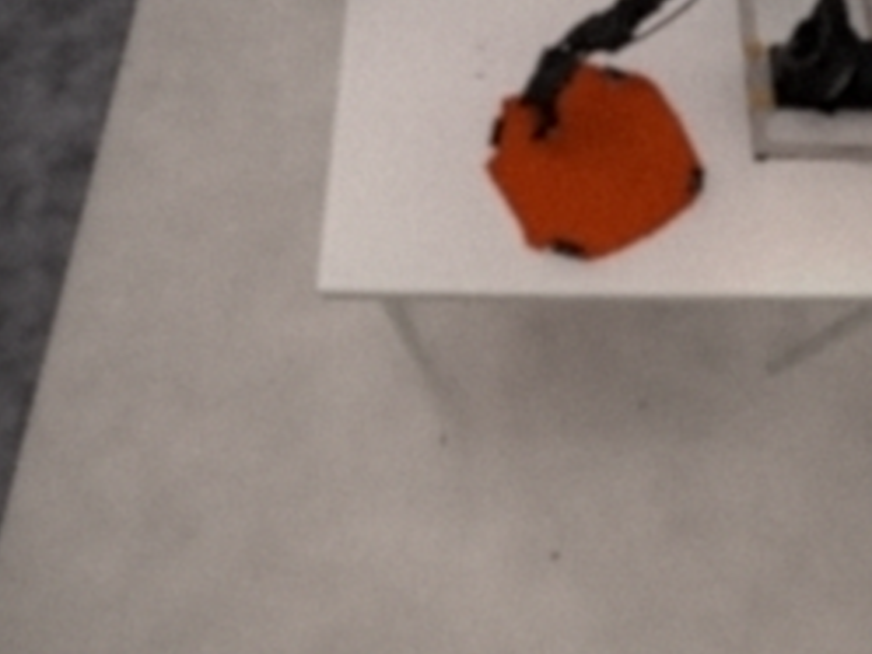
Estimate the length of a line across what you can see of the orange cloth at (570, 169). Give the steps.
Real size: about 30.5 cm
Edge pixels: (504, 203), (678, 116)
Apparent size = sqrt((678 - 504)^2 + (203 - 116)^2) = 195 px
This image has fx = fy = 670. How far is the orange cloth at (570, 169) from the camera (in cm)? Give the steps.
Distance from the camera = focal length * real size / apparent size = 670 * 30.5 / 195 = 104.8 cm
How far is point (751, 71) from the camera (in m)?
1.035
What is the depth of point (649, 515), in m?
1.543
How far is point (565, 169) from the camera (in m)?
1.001
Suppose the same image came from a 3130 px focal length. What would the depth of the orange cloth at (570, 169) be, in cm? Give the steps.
Distance from the camera = focal length * real size / apparent size = 3130 * 30.5 / 195 = 489.6 cm
